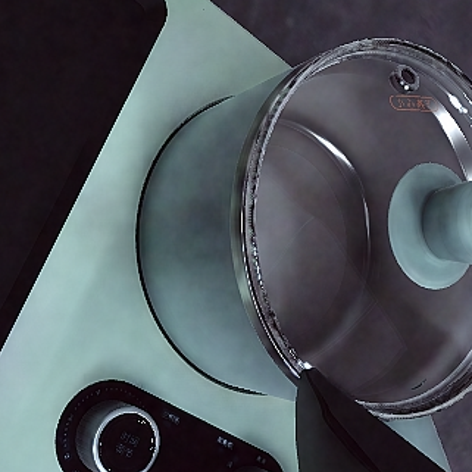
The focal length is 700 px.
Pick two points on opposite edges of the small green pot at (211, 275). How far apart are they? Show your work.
True size ≈ 12.9 cm
Edge pixels: (211, 376), (238, 94)
Size in pixels = √((238 - 211)² + (376 - 94)²) = 283 px
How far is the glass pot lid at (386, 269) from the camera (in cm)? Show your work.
True size ≈ 15.4 cm
Edge pixels: (386, 38), (386, 419)
Size in pixels = 419 - 38 = 381 px
Distance = focal length · true size / size in pixels = 700 · 15.4 / 381 = 28.3 cm
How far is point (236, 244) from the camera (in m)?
0.26
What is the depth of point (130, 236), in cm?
33.1
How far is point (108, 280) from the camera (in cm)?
32.5
